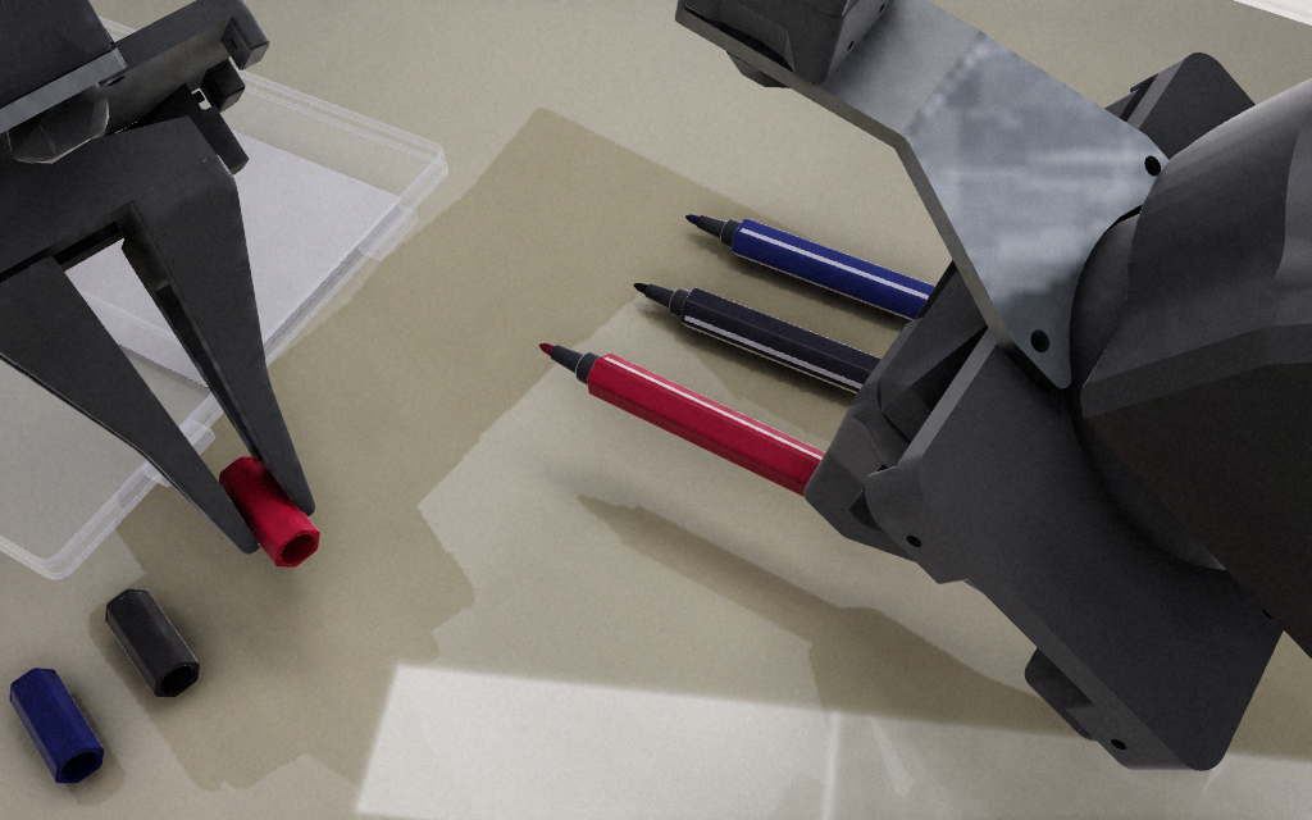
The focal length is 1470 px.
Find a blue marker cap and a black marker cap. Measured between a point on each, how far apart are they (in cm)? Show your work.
Blue marker cap: at (50, 698), depth ≈ 32.5 cm
Black marker cap: at (159, 638), depth ≈ 33.2 cm
Offset across the image ≈ 2.5 cm
Depth offset = 33.2 - 32.5 = 0.7 cm
Distance = sqrt(offset across the image^2 + depth offset^2) = sqrt(2.5^2 + 0.7^2) = 2.6 cm
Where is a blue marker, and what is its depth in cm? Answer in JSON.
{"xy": [888, 294], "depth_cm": 37.7}
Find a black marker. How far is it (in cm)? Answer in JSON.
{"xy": [771, 331], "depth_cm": 37.1}
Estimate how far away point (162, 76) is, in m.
0.312
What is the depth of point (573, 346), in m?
0.388
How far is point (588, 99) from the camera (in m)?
0.448
